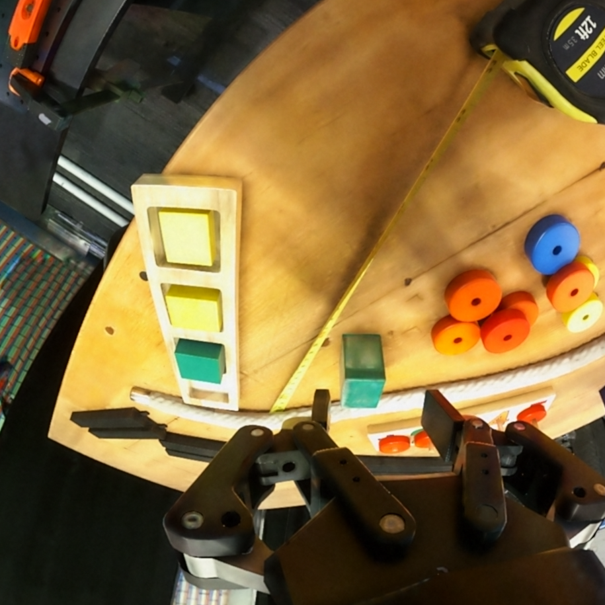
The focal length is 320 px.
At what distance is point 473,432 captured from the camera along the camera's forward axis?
0.104m

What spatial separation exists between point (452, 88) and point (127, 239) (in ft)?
0.615

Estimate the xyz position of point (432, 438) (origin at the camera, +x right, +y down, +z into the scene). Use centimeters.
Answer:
(6.4, 6.5, 13.7)

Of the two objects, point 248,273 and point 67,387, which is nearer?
point 248,273

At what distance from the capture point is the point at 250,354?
243 mm

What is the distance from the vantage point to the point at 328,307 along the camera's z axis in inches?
8.06

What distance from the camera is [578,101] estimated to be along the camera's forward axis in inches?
2.85

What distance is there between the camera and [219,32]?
0.611 metres

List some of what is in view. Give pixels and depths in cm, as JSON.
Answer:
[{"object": "tape measure", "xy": [554, 76], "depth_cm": 7.0}, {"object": "red ring", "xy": [496, 341], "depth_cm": 18.9}, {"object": "teal block", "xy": [367, 381], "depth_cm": 19.5}, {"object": "orange ring", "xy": [463, 289], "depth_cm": 17.3}, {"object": "white rope", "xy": [469, 387], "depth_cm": 24.7}]

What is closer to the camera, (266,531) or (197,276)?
(197,276)

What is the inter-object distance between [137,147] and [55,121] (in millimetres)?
905

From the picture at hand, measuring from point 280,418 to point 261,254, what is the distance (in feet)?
0.598

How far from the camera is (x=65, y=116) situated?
0.615 feet

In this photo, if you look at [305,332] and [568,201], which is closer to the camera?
[568,201]

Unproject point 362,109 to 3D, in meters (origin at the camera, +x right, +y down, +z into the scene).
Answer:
(0.025, -0.084, 0.120)

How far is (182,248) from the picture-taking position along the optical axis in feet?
0.526

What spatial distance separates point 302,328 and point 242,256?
6.9cm

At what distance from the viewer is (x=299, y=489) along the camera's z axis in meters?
0.109
